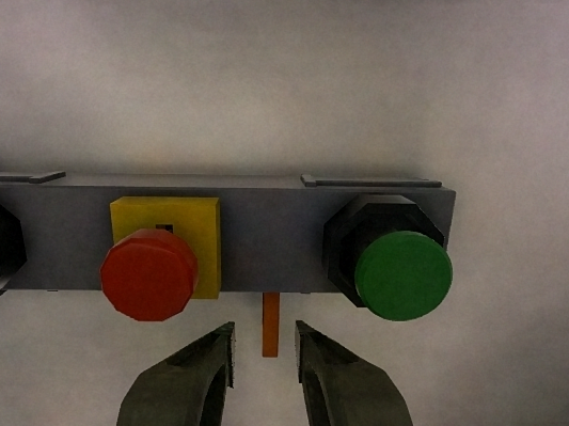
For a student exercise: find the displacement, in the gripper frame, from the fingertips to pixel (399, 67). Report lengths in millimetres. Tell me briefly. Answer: 64 mm to the right, 127 mm up and 25 mm forward to reach pixel (399, 67).
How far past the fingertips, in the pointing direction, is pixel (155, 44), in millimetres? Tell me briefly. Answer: 24 mm or so.
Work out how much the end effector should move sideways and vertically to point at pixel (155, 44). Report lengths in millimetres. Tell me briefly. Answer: I'd say 52 mm to the left and 138 mm up.
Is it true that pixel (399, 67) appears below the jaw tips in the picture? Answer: No.
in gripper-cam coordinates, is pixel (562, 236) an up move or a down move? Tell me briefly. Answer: It's up.
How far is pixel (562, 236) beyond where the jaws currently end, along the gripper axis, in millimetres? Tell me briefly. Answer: Looks like 25 mm.
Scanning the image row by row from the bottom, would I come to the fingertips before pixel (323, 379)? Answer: No.
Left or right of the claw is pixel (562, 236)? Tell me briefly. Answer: Going by the photo, right.
